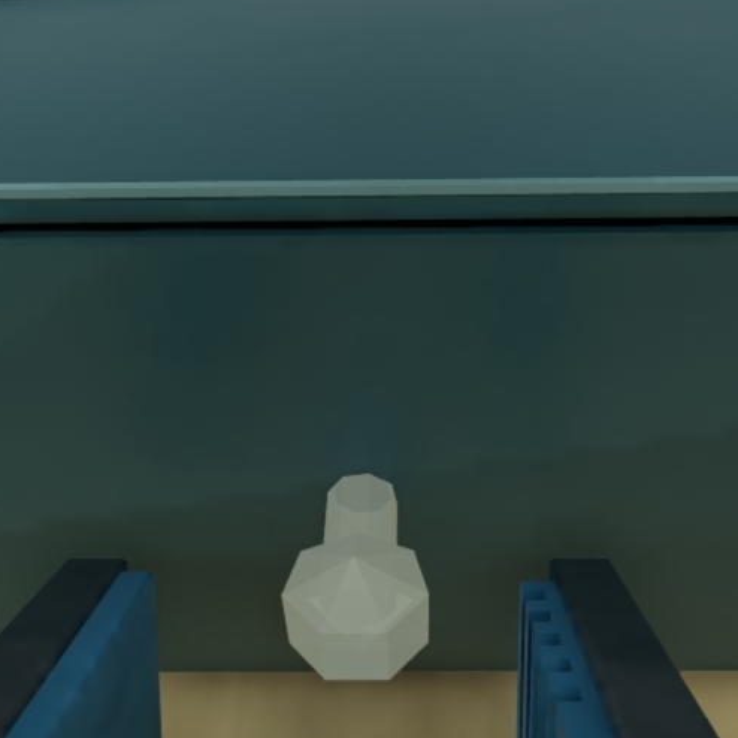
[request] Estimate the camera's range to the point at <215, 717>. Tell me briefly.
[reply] About 12.8 cm.
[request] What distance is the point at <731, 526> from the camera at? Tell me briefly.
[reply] Around 10.6 cm.
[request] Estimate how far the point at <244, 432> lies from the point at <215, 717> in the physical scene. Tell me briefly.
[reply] It comes to 5.2 cm.
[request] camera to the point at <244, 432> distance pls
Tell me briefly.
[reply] The point at <244, 432> sits about 9.7 cm away.
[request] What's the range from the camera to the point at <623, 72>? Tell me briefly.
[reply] Maybe 9.2 cm.
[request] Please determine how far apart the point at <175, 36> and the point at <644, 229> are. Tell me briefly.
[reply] Around 5.8 cm.
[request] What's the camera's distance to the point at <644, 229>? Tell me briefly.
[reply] Roughly 7.9 cm.
